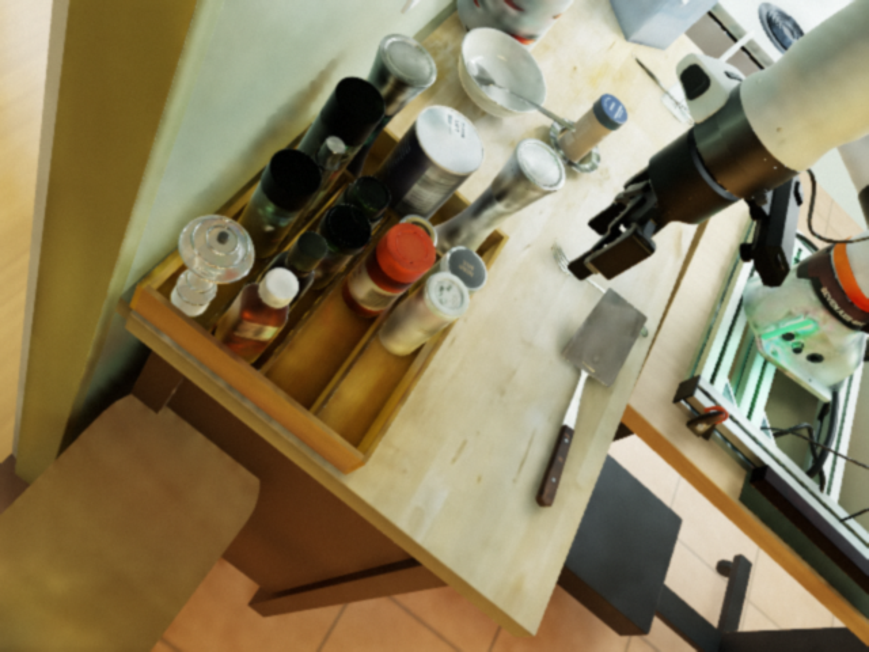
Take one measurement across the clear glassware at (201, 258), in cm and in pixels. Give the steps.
Physical span ≈ 5.5 cm
Edges: (179, 233), (224, 283)
Span in the image = √((224 − 179)² + (283 − 233)²) = 67 px
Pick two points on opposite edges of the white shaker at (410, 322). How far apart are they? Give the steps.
Physical span ≈ 4.6 cm
Edges: (397, 306), (425, 340)
Span in the image = √((425 − 397)² + (340 − 306)²) = 44 px
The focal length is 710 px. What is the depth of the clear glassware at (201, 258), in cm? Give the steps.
Distance = focal length × physical span ÷ span in the image = 710 × 5.5 ÷ 67 = 58.3 cm
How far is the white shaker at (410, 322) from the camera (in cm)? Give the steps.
Distance = focal length × physical span ÷ span in the image = 710 × 4.6 ÷ 44 = 74.2 cm
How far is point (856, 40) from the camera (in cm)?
47.5
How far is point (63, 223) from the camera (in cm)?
56.8
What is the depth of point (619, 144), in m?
1.165
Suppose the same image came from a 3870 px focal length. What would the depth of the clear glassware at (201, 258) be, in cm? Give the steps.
Distance = focal length × physical span ÷ span in the image = 3870 × 5.5 ÷ 67 = 317.7 cm
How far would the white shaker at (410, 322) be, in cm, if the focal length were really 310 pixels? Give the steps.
Distance = focal length × physical span ÷ span in the image = 310 × 4.6 ÷ 44 = 32.4 cm
